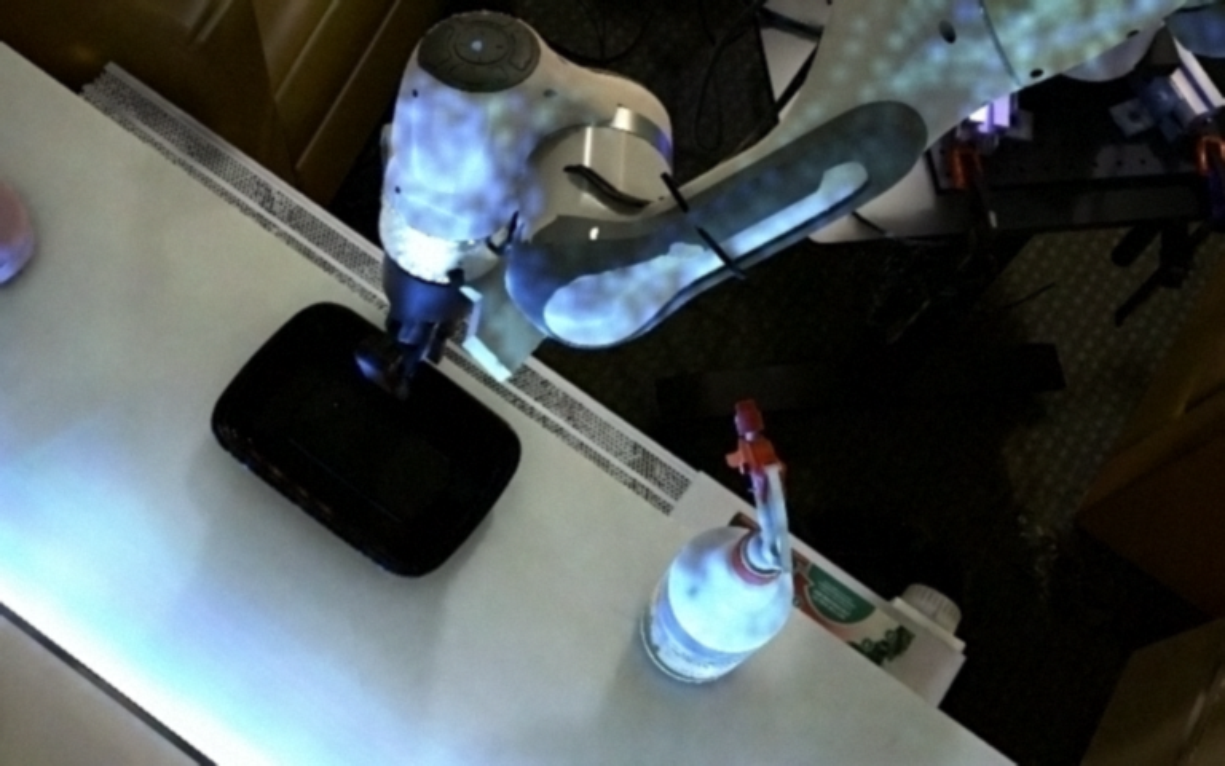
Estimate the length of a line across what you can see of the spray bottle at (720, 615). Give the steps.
True size ≈ 8.1 cm
Edges: (672, 563), (754, 651)
Size in pixels = sqrt((754 - 672)^2 + (651 - 563)^2) = 120 px
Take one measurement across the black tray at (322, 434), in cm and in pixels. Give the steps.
True size ≈ 22.6 cm
Edges: (255, 353), (481, 523)
Size in pixels = sqrt((481 - 255)^2 + (523 - 353)^2) = 283 px
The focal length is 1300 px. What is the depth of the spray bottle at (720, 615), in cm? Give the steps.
Depth = focal length * true size / size in pixels = 1300 * 8.1 / 120 = 87.8 cm
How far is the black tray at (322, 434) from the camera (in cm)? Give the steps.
Depth = focal length * true size / size in pixels = 1300 * 22.6 / 283 = 103.8 cm
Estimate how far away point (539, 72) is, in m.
0.762
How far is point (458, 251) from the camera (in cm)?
85.2
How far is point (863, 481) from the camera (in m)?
1.935
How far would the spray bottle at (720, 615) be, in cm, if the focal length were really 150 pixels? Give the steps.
Depth = focal length * true size / size in pixels = 150 * 8.1 / 120 = 10.1 cm
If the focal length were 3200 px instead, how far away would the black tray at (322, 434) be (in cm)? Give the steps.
Depth = focal length * true size / size in pixels = 3200 * 22.6 / 283 = 255.5 cm
